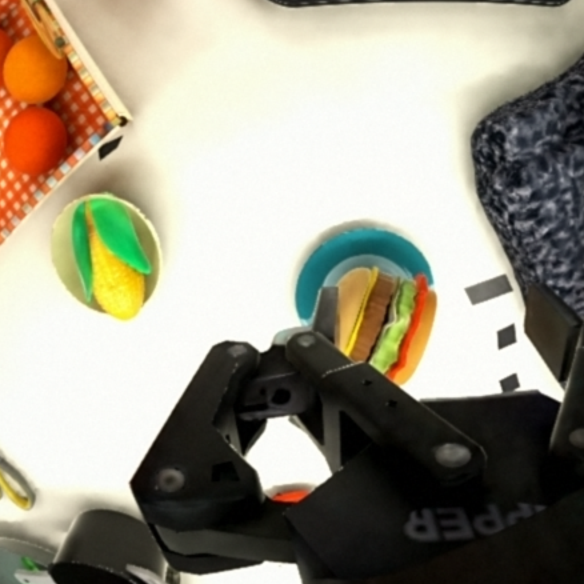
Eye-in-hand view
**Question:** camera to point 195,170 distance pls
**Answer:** 28.6 cm from the camera.

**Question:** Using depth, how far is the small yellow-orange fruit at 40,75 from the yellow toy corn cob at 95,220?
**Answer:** About 9.9 cm apart.

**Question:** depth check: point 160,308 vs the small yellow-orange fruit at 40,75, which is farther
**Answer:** Point 160,308 is the farther one.

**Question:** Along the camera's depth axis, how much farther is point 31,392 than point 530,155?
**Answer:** My estimate is 12.8 cm.

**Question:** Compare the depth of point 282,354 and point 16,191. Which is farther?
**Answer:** Point 16,191 is more distant.

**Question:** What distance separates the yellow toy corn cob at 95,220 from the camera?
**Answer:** Roughly 25.9 cm.

